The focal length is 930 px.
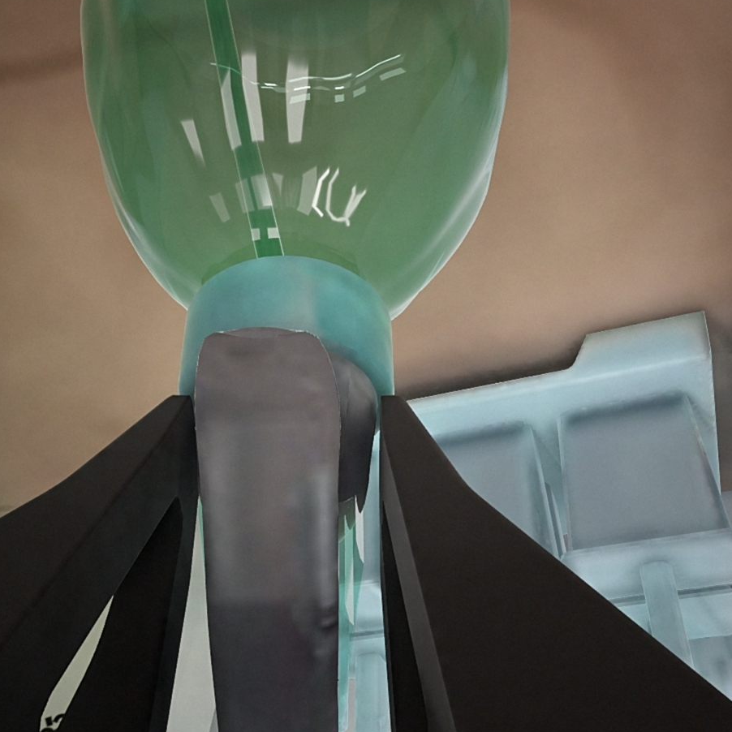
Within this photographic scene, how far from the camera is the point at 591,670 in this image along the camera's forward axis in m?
0.063

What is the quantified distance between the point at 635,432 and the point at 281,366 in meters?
0.293

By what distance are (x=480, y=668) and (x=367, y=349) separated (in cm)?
6.6

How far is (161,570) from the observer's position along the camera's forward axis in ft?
0.383

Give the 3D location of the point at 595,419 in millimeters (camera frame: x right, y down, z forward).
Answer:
(92, 22, 371)

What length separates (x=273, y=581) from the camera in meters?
0.099

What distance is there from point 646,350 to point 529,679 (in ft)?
1.040

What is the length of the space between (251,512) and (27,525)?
23 mm

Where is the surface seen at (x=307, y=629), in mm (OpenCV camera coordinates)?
(-6, 29, 100)

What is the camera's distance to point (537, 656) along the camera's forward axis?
0.212 feet

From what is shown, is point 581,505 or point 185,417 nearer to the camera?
point 185,417

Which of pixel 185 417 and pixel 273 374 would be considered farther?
pixel 185 417

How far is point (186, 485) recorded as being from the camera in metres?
0.123

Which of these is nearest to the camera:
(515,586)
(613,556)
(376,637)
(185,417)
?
(515,586)

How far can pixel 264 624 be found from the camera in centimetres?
10.0

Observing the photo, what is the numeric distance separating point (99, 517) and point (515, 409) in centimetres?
30.3

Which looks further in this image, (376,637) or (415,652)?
(376,637)

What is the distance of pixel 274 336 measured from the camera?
0.285 ft

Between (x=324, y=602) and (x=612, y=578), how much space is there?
271 mm

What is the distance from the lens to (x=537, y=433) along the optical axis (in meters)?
0.391

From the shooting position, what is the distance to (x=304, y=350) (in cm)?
9.1

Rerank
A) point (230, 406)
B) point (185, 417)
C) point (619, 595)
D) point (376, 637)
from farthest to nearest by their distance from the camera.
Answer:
point (376, 637) > point (619, 595) > point (185, 417) > point (230, 406)

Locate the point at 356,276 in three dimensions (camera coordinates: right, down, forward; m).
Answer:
(-0.001, -0.013, 0.131)
